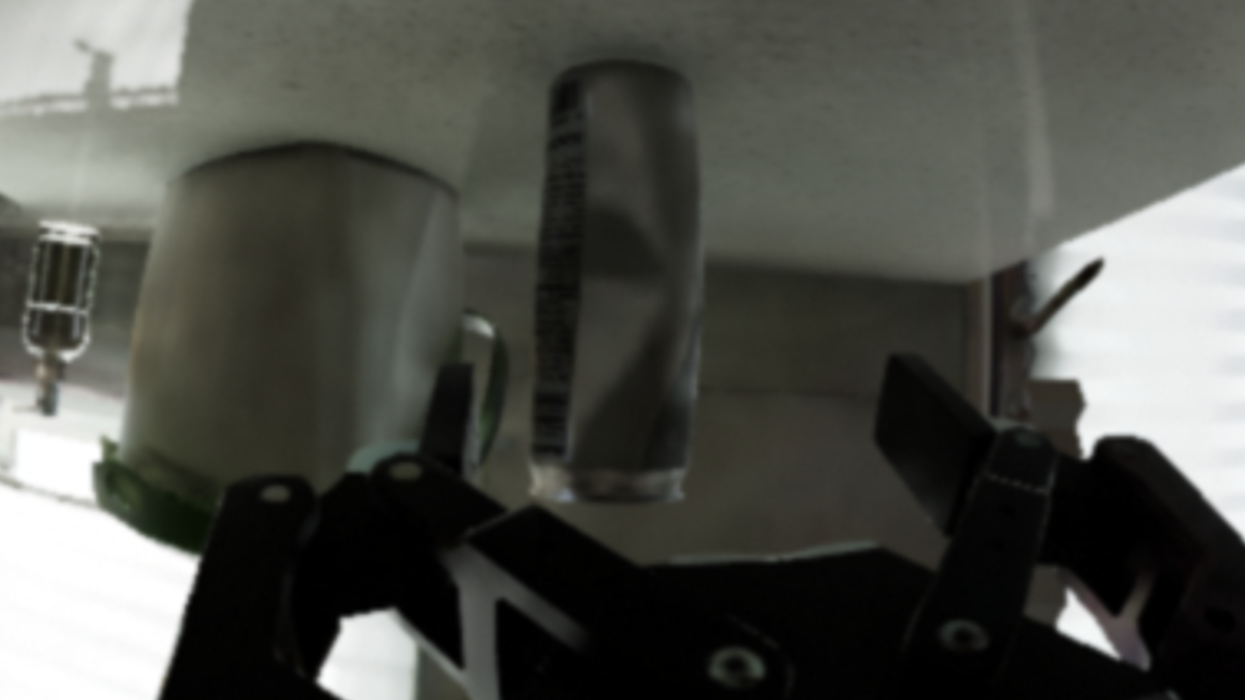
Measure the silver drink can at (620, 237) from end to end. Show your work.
True size ≈ 15.3 cm
Endpoints: (606, 504), (631, 56)
Apparent size = √((631 - 606)² + (504 - 56)²) = 449 px
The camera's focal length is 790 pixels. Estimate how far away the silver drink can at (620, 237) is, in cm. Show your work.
Distance = focal length · true size / apparent size = 790 · 15.3 / 449 = 26.9 cm
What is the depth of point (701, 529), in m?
0.668
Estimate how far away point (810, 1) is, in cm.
21.9
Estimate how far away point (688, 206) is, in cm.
26.4
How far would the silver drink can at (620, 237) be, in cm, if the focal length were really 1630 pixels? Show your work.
Distance = focal length · true size / apparent size = 1630 · 15.3 / 449 = 55.5 cm
